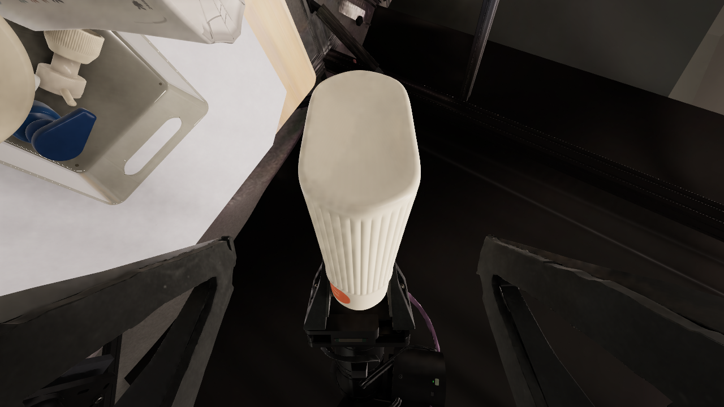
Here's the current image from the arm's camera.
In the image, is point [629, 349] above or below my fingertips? In the image, point [629, 349] is below the fingertips.
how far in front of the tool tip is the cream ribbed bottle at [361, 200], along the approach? Estimated 1.0 inches.
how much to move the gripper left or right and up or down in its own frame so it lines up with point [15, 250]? It's 14.7 inches left and 4.9 inches down.
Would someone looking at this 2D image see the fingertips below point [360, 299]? No.
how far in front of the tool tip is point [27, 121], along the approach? Estimated 6.9 inches.
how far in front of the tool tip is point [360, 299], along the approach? Estimated 3.1 inches.
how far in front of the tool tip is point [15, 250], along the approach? Estimated 6.7 inches.
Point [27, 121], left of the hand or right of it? Left, I think.
